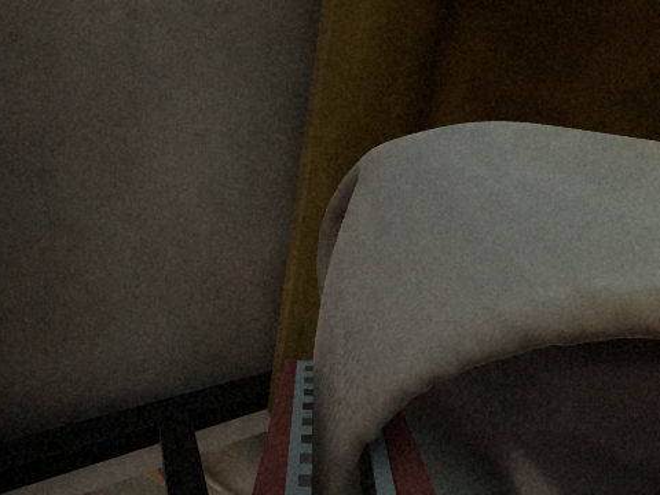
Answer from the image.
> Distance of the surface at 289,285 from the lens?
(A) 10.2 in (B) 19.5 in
(A) 10.2 in
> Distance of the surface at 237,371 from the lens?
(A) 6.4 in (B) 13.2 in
(B) 13.2 in
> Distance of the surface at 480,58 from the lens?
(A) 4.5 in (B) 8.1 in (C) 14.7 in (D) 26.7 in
(B) 8.1 in
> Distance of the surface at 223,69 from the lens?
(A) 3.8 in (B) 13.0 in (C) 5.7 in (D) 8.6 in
(D) 8.6 in
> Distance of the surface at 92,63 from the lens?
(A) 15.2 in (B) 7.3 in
(B) 7.3 in
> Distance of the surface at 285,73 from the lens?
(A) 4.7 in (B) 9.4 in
(B) 9.4 in
